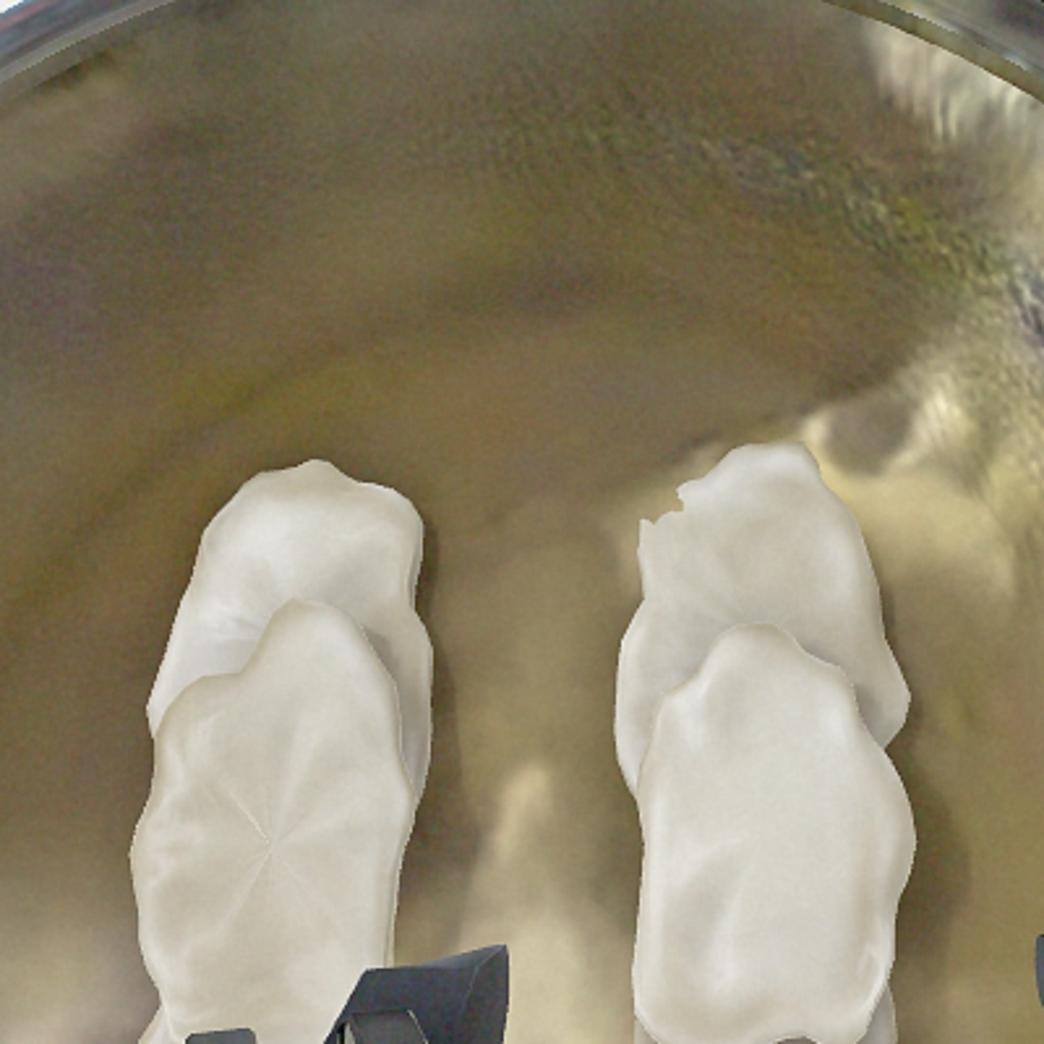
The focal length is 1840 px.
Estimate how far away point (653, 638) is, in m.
0.334
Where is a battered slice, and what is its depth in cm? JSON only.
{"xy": [732, 755], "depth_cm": 31.5}
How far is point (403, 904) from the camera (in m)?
0.327
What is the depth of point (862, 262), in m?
0.334
